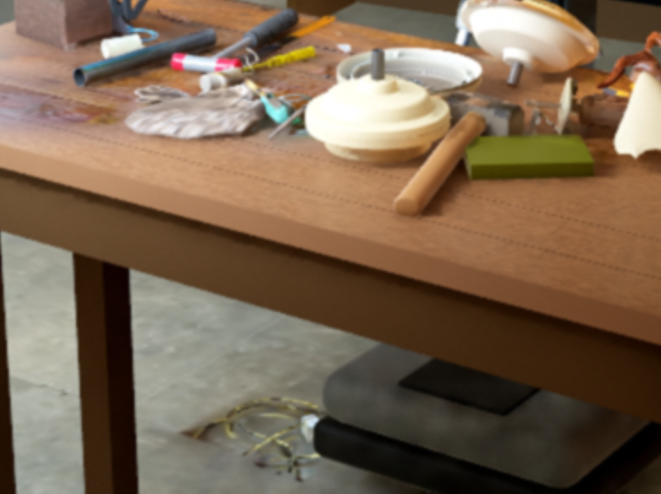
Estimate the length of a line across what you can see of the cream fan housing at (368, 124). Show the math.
Actual size ≈ 14.0 cm
Edge pixels: (334, 153), (417, 85)
Apparent size = √((417 - 334)² + (153 - 85)²) = 107 px
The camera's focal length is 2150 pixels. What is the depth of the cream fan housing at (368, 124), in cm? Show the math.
Depth = focal length · actual size / apparent size = 2150 · 14.0 / 107 = 281.3 cm
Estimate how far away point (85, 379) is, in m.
3.215
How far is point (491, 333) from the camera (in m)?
2.367
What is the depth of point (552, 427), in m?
3.297
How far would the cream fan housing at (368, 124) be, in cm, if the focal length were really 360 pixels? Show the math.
Depth = focal length · actual size / apparent size = 360 · 14.0 / 107 = 47.1 cm
